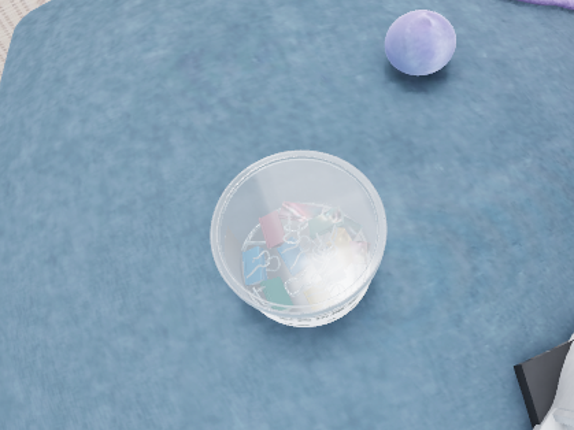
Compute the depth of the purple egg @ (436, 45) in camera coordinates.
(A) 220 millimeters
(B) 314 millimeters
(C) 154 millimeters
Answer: B
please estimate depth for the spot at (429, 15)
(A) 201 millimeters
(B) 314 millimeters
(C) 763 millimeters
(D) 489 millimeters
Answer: B
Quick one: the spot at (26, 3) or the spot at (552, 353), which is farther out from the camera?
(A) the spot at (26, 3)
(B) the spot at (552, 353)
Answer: A
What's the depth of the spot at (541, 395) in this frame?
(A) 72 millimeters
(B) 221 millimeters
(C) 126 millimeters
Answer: B
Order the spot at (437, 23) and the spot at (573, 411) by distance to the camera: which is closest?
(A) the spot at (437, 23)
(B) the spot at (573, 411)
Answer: B
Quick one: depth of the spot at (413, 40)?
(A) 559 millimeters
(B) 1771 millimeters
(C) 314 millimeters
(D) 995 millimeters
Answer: C
